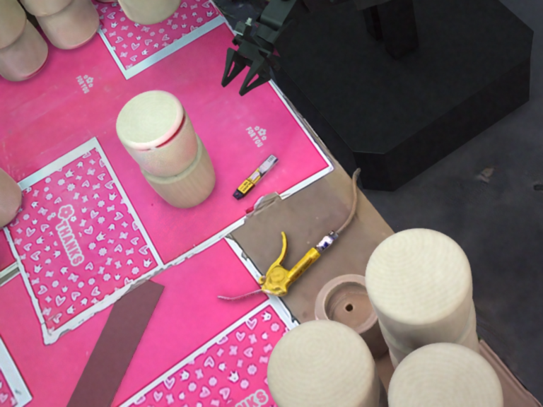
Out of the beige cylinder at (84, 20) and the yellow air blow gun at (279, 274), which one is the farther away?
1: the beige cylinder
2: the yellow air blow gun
1
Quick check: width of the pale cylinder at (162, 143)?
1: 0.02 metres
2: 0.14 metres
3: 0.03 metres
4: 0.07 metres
2
